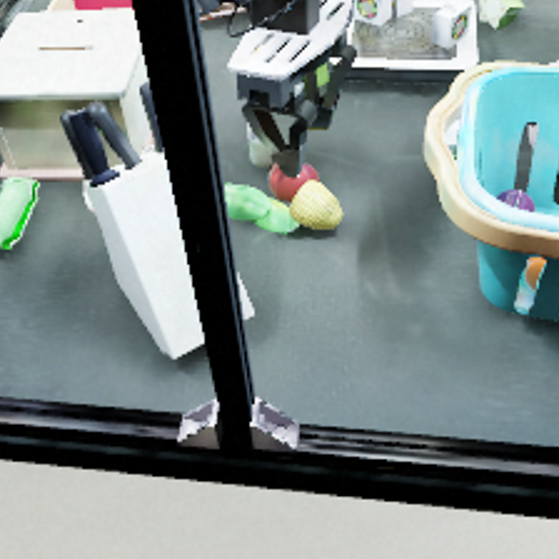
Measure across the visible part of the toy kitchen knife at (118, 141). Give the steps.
True size ≈ 5.5 cm
Opposite edges: (91, 102), (135, 166)
Size in pixels = √((135 - 91)² + (166 - 102)²) = 78 px
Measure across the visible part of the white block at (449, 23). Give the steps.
True size ≈ 5.0 cm
Opposite edges: (446, 47), (454, 0)
Size in pixels = √((454 - 446)² + (47 - 0)²) = 48 px
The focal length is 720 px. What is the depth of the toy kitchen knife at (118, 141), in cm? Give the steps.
Distance = focal length · true size / size in pixels = 720 · 5.5 / 78 = 50.8 cm
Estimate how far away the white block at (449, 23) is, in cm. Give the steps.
Distance = focal length · true size / size in pixels = 720 · 5.0 / 48 = 75.0 cm
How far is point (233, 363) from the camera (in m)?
0.411
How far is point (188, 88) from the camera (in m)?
0.287
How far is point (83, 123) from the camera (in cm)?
50.0
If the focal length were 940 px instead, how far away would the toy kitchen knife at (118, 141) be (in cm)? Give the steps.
Distance = focal length · true size / size in pixels = 940 · 5.5 / 78 = 66.3 cm
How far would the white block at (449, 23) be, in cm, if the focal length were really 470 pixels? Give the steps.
Distance = focal length · true size / size in pixels = 470 · 5.0 / 48 = 49.0 cm
